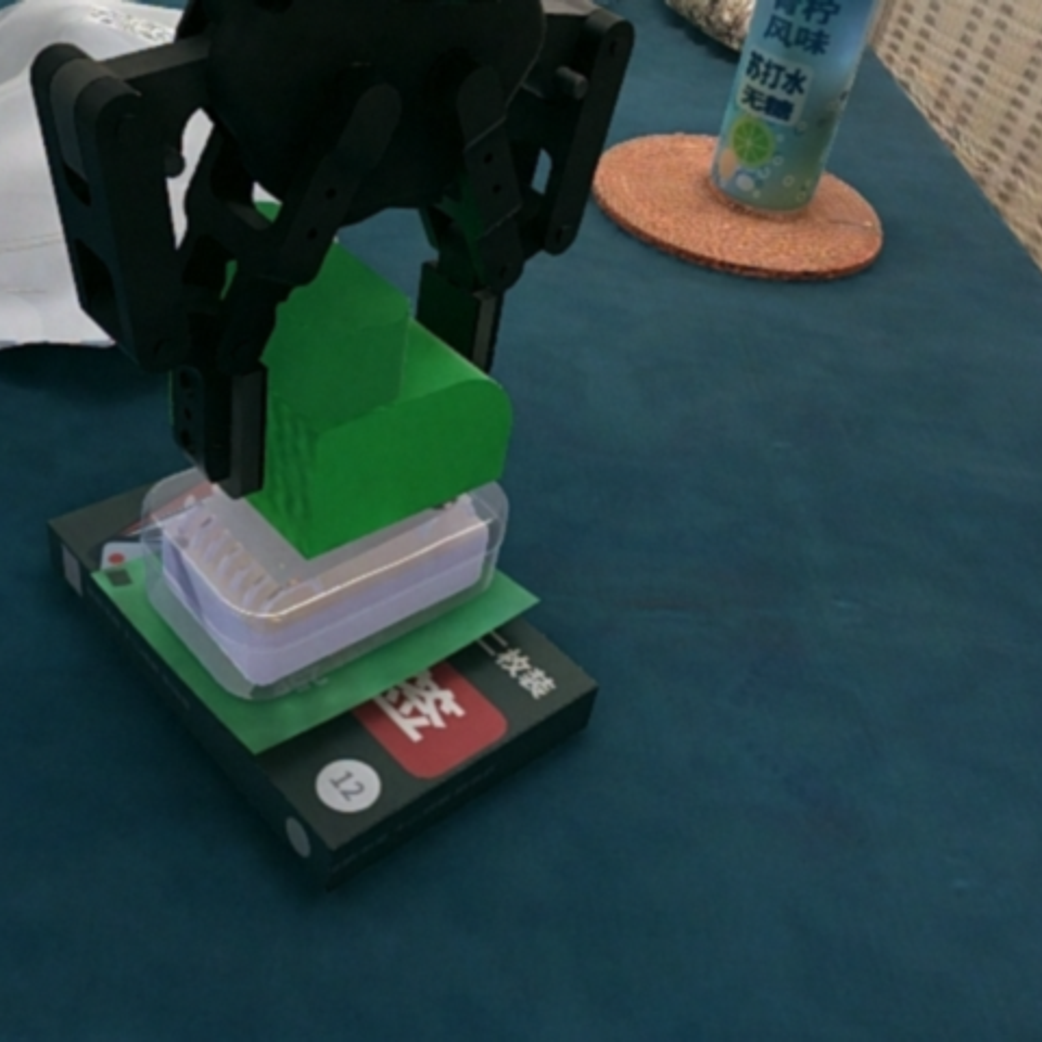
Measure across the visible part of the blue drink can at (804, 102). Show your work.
Physical size ≈ 5.6 cm
Endpoints: (736, 79), (842, 115)
Size in pixels = sqrt((842 - 736)^2 + (115 - 79)^2) = 112 px
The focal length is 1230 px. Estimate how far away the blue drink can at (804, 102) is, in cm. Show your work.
Depth = focal length * physical size / size in pixels = 1230 * 5.6 / 112 = 61.5 cm
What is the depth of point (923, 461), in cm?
49.8
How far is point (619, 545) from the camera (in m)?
0.428
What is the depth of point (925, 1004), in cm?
31.0
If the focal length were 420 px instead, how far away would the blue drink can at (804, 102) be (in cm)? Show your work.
Depth = focal length * physical size / size in pixels = 420 * 5.6 / 112 = 21.0 cm
